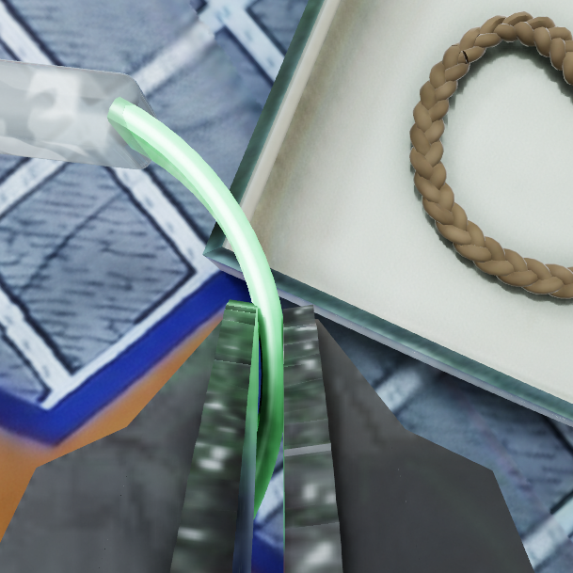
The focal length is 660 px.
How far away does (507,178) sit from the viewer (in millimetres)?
137

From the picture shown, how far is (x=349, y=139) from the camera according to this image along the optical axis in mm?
137

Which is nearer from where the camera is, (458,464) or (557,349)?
(458,464)

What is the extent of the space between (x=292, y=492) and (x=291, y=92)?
86mm

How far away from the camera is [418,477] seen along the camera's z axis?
0.044 metres

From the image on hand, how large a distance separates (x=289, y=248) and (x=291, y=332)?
0.249 feet

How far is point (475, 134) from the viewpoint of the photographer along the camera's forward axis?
0.138m

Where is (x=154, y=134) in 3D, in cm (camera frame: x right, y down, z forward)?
(-1.4, -1.7, 7.2)

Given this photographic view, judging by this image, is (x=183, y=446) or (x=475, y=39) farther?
(x=475, y=39)

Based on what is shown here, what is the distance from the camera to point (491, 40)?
0.131 m

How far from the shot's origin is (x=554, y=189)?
0.450 feet

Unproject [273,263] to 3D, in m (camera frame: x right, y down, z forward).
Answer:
(-0.003, -0.005, 0.136)

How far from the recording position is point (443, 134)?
138 mm

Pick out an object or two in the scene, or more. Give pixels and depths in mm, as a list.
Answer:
- brown braided hair tie (432,198): 131 mm

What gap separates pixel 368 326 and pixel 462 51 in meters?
0.064

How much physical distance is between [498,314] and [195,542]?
112mm

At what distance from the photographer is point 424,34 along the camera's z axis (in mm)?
139
